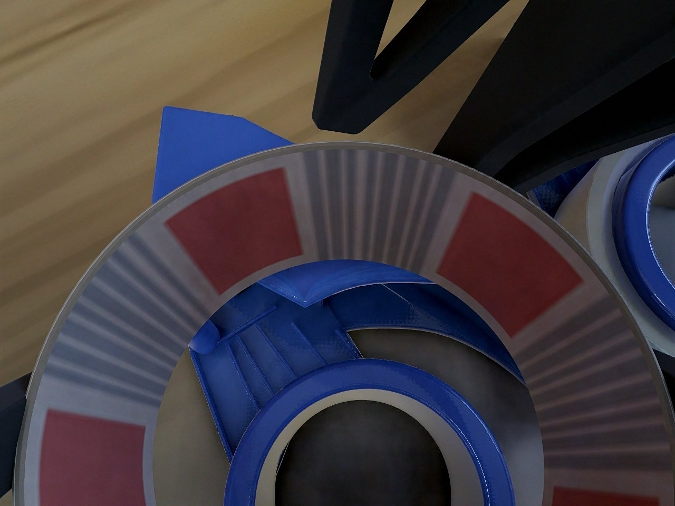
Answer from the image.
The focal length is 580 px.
The camera's distance to the red striped tape roll at (x=614, y=411) comes out to 8.1 cm.
The spot at (x=608, y=474) appears at a camera distance of 8.2 cm.
Along the camera's viewing axis, the spot at (x=52, y=177) is 22.1 cm out.
In this image, the depth of the spot at (x=32, y=92) is roughly 23.2 cm.
